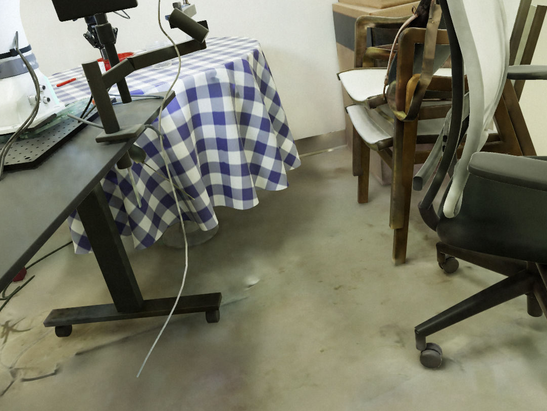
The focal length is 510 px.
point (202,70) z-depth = 1.6 meters
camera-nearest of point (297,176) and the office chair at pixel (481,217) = the office chair at pixel (481,217)
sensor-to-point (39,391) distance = 1.6 meters
